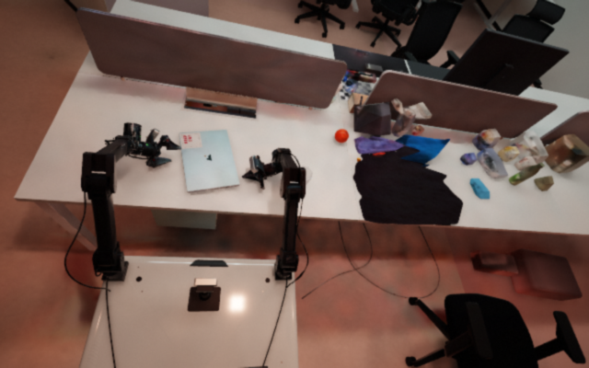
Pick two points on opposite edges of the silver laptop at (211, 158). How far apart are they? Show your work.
Physical size ~ 22.2 cm
Endpoints: (183, 163), (232, 156)
Apparent size = sqrt((232 - 183)**2 + (163 - 156)**2) = 49 px
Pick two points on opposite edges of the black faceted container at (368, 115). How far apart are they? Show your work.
Physical size ~ 20.7 cm
Endpoints: (353, 115), (391, 115)
Apparent size = 391 - 353 = 38 px
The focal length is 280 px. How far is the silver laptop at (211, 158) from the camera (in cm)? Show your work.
Distance = focal length * physical size / apparent size = 280 * 22.2 / 49 = 126.9 cm
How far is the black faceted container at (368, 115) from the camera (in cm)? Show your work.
Distance = focal length * physical size / apparent size = 280 * 20.7 / 38 = 152.5 cm
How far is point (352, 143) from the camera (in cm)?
162.7
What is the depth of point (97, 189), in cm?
81.5
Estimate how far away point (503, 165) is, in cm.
186.8
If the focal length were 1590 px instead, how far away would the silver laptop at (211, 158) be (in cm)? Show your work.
Distance = focal length * physical size / apparent size = 1590 * 22.2 / 49 = 720.4 cm
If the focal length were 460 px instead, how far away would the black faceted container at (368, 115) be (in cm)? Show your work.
Distance = focal length * physical size / apparent size = 460 * 20.7 / 38 = 250.6 cm
